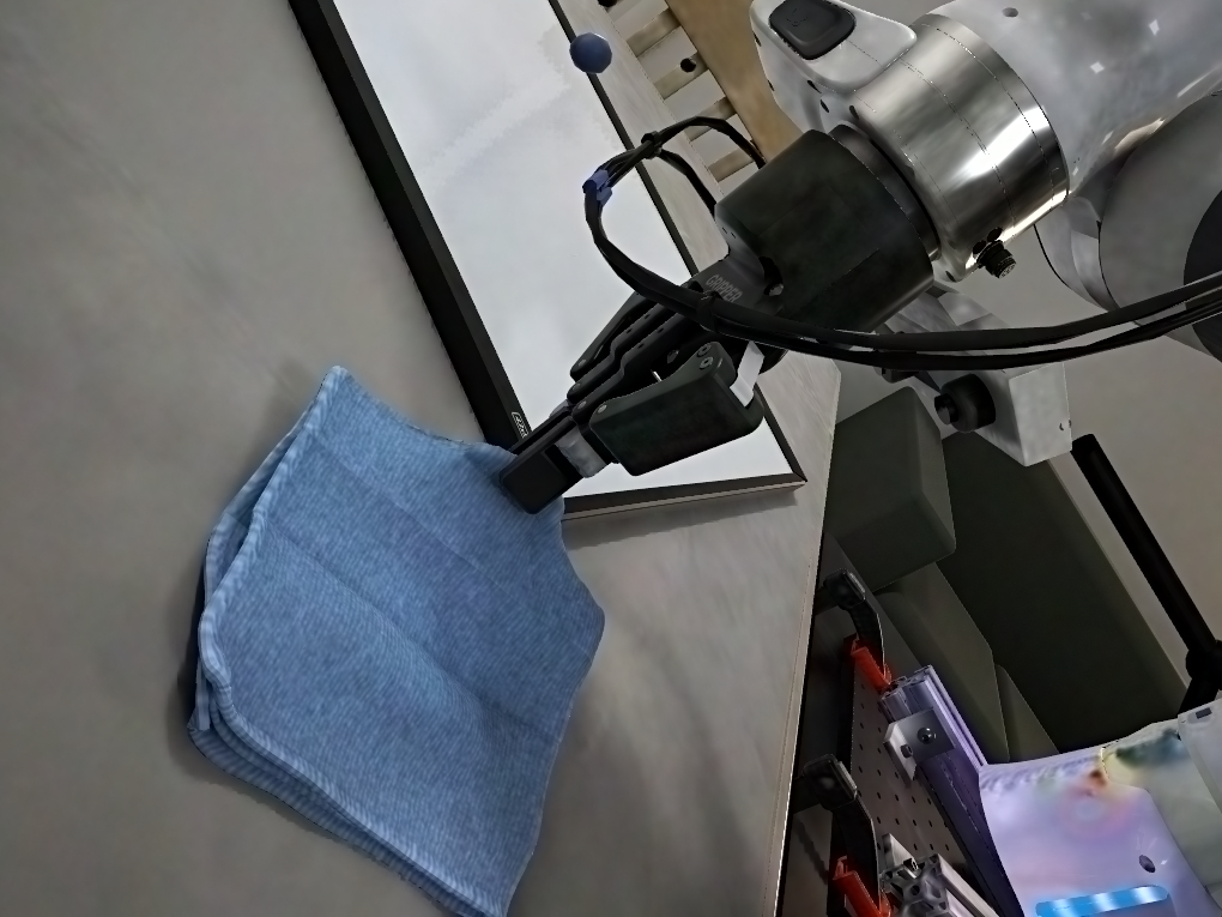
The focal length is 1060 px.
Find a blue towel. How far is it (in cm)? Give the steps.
Location: (339, 656)
Edges: (310, 821), (498, 446)
Size in the image = sqrt((498 - 310)**2 + (821 - 446)**2) = 419 px
Physical size ~ 14.8 cm
Distance = focal length * physical size / size in the image = 1060 * 14.8 / 419 = 37.4 cm
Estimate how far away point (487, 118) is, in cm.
69.9
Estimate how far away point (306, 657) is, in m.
0.334
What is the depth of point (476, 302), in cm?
55.4
